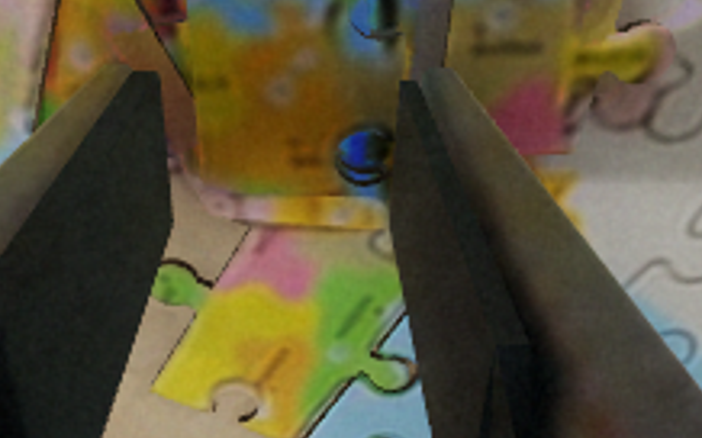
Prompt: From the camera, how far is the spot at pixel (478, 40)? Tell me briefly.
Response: Maybe 8.4 centimeters.

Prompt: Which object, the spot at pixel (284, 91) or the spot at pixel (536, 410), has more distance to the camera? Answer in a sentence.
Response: The spot at pixel (284, 91) is further.

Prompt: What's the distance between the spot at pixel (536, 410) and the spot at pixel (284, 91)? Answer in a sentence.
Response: It's about 5.5 centimeters.

